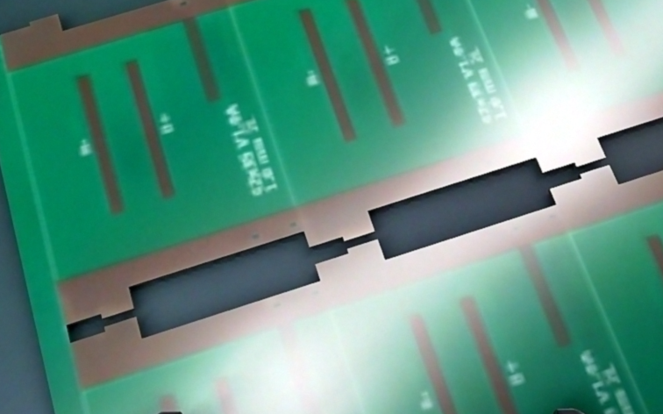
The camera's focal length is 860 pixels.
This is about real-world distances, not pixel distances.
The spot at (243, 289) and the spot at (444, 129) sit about 0.04 m from each other.
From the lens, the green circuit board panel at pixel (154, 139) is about 0.13 m away.
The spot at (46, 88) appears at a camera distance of 0.13 m.
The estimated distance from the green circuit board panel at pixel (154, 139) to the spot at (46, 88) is 0.02 m.
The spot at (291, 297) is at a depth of 0.12 m.
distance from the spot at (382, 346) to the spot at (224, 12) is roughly 0.06 m
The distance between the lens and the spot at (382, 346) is 0.12 m.
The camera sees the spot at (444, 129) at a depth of 0.13 m.
